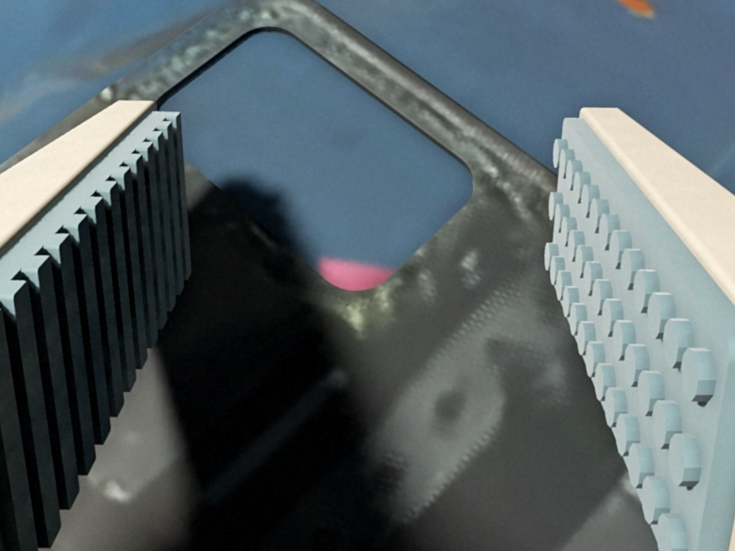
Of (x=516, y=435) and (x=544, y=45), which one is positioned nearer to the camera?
(x=516, y=435)

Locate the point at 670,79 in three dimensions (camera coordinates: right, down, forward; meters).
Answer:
(0.041, -0.027, 0.126)

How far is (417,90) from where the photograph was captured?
123 millimetres

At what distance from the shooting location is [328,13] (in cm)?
12.9

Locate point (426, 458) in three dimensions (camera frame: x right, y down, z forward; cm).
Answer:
(0.6, 2.0, 10.0)

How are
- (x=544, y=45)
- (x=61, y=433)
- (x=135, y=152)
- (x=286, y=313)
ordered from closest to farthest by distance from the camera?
(x=61, y=433) < (x=135, y=152) < (x=286, y=313) < (x=544, y=45)

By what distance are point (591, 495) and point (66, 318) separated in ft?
0.192

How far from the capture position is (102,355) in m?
0.075

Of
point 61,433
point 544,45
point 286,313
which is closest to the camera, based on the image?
point 61,433

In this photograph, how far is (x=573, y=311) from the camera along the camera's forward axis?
3.54 inches

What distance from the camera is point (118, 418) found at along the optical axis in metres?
0.103

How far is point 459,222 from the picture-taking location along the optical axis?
114mm

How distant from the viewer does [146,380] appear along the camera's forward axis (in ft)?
0.345

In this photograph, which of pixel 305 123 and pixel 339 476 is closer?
pixel 339 476

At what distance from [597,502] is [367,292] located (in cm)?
3.5

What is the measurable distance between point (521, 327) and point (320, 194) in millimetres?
31

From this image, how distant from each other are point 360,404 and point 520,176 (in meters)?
0.036

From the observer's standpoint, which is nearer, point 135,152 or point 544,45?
point 135,152

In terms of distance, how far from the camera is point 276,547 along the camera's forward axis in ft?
0.316

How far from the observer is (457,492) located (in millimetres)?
99

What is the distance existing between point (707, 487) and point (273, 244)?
0.068 metres

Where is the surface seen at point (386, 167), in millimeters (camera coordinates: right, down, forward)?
(3, -14, 120)
